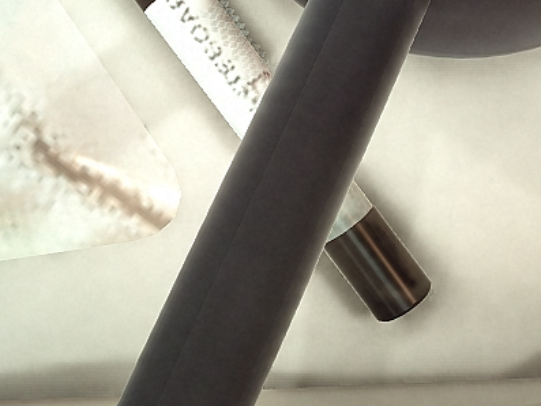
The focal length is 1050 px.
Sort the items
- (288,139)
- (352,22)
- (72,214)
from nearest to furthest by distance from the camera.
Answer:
(288,139)
(352,22)
(72,214)

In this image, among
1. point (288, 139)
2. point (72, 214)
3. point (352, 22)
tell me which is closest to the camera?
point (288, 139)

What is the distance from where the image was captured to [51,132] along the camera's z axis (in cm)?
27.4

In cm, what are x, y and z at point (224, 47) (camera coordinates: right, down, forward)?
(-1.2, -4.0, 27.2)

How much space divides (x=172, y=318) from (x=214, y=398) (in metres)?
0.015

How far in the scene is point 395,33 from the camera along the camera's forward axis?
0.219 meters

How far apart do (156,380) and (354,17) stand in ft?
0.336

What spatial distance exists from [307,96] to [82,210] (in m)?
0.109

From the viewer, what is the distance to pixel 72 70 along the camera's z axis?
0.920 feet

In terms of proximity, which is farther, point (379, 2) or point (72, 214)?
point (72, 214)

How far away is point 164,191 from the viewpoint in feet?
0.937

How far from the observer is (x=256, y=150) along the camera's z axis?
0.179 meters

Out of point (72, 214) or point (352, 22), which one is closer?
point (352, 22)

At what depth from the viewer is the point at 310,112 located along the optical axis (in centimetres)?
18.6

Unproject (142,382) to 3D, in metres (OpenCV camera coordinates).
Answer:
(-0.017, 0.024, 0.139)

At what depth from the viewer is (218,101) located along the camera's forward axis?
10.89 inches

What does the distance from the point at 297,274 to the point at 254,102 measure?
0.385 ft

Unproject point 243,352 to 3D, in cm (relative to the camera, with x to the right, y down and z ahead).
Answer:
(-0.4, 2.0, 14.5)

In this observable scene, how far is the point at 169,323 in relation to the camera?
14.7 centimetres

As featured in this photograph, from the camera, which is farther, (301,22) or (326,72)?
(301,22)

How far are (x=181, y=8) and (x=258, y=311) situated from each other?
13.7cm

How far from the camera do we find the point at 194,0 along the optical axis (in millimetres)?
270

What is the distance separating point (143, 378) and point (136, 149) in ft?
0.494
